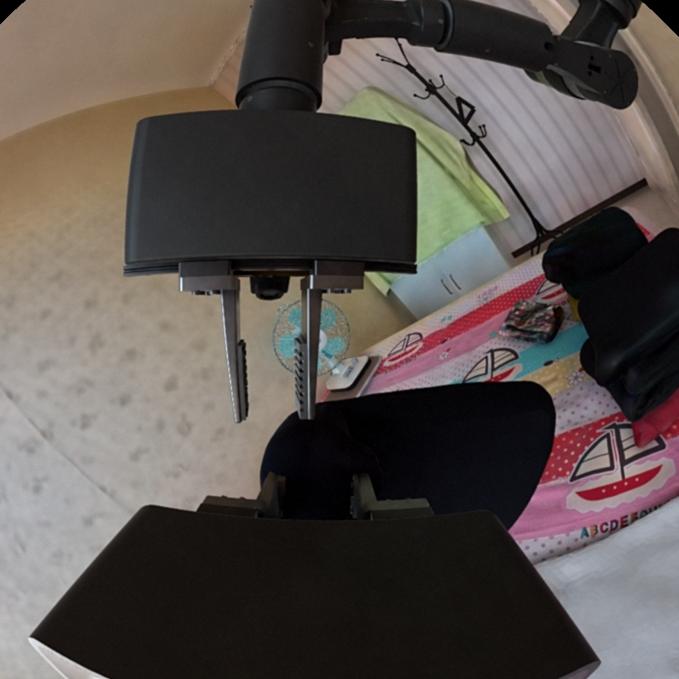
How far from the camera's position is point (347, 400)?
0.216 meters

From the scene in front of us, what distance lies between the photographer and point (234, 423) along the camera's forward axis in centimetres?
122.2

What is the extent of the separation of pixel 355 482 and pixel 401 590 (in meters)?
0.077

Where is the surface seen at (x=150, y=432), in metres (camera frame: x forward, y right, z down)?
(0.987, -0.672, 0.322)

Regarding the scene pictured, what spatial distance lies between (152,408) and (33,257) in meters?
0.816

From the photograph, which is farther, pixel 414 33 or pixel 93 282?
pixel 93 282

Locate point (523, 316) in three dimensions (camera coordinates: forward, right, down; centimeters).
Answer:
(78.7, 50.0, -6.8)

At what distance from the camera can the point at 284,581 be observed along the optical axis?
0.070 metres

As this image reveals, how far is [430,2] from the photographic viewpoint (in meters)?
0.150

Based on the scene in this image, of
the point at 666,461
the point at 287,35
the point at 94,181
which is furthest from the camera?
the point at 94,181

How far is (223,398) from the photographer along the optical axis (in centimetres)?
123.5

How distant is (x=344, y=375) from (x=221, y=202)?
1210mm

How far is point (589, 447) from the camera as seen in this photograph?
42.8 cm

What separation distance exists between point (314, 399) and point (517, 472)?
21.2 cm

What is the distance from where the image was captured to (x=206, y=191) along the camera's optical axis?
125mm

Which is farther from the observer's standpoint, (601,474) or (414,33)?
(601,474)

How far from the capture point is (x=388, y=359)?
1.290m
